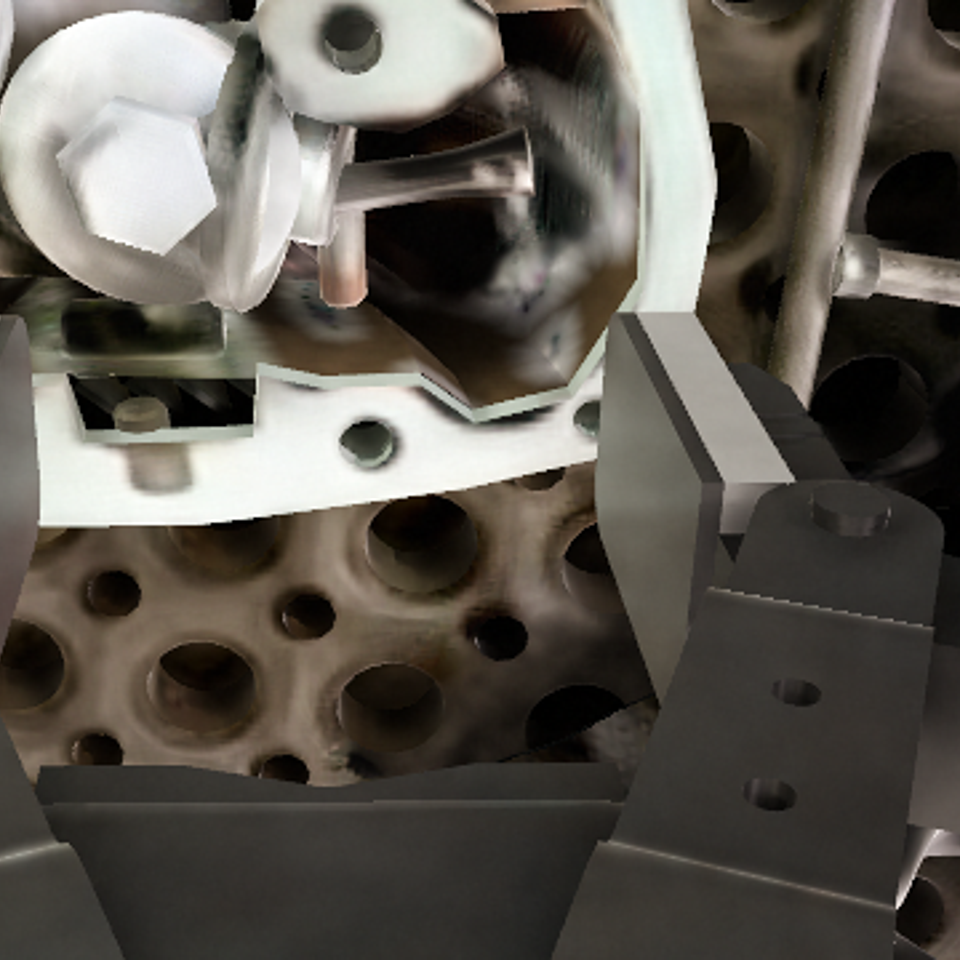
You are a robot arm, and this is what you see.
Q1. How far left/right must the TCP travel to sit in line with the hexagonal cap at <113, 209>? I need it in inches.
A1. left 1

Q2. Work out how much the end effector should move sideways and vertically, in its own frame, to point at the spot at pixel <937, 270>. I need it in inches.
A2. right 4 and down 1

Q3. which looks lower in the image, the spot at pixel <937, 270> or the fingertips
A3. The fingertips

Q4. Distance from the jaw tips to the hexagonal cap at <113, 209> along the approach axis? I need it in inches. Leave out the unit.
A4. 3

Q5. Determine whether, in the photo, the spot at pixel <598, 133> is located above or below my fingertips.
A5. Above

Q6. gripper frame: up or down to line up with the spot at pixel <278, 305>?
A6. down

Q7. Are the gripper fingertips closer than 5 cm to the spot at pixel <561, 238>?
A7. No

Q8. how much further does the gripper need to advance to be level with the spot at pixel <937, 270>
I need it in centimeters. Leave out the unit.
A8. 12

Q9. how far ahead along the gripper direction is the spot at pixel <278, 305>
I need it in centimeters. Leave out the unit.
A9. 11

